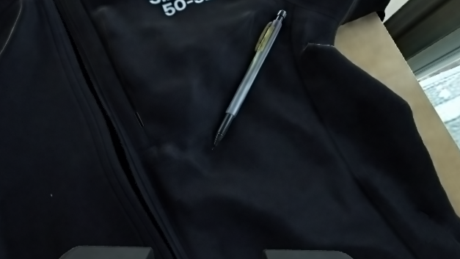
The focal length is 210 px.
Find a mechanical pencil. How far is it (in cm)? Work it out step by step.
Position in the image: (268, 37)
Edges: (213, 145), (281, 10)
Size in pixels = √((281 − 213)² + (145 − 10)²) = 151 px
True size ≈ 14.1 cm
Depth = focal length × true size / size in pixels = 210 × 14.1 / 151 = 19.6 cm
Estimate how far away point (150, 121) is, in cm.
17.9
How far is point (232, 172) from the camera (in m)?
0.180
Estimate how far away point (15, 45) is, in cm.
17.9
